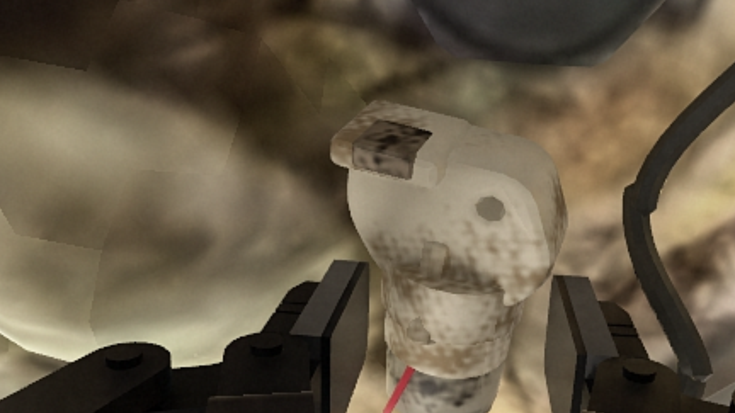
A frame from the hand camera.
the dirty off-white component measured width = 4cm
